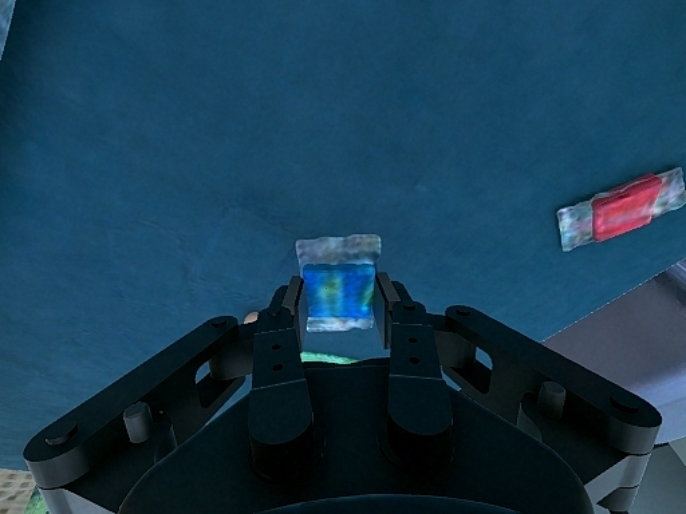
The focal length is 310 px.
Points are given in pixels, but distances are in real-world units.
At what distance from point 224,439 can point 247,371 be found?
0.047 m

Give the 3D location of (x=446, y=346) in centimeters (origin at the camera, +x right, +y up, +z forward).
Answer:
(3.7, -3.1, 10.8)

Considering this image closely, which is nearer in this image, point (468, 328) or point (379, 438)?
point (379, 438)

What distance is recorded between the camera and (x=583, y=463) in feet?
0.206

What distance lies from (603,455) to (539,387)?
17 millimetres

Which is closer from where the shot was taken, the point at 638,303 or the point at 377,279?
the point at 377,279

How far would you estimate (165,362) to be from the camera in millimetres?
87

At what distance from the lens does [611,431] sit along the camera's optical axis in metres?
0.065

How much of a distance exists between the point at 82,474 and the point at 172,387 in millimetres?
23

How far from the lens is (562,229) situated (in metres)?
0.211

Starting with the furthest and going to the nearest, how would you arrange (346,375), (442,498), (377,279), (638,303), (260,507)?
(638,303), (377,279), (346,375), (260,507), (442,498)

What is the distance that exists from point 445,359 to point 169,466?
0.087 m

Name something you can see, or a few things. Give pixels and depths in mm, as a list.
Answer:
- blue wrapped candy (340, 305): 158 mm
- red wrapped candy (662, 196): 195 mm

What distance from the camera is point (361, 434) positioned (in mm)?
63

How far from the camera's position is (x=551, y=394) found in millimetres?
72

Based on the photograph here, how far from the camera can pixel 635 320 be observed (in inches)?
15.56

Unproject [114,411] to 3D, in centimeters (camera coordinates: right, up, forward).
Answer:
(-5.2, -3.5, 7.0)

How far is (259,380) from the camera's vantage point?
0.071 metres
